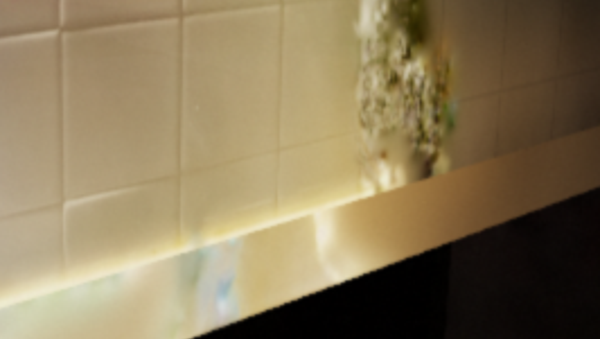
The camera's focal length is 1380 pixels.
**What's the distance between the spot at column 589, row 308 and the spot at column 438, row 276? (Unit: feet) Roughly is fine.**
1

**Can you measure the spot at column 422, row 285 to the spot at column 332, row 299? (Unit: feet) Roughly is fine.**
1

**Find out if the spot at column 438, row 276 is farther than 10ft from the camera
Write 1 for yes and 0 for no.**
0

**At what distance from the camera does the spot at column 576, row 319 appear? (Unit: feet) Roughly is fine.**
8

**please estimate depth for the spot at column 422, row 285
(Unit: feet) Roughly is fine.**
8

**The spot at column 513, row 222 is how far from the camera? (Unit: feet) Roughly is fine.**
8

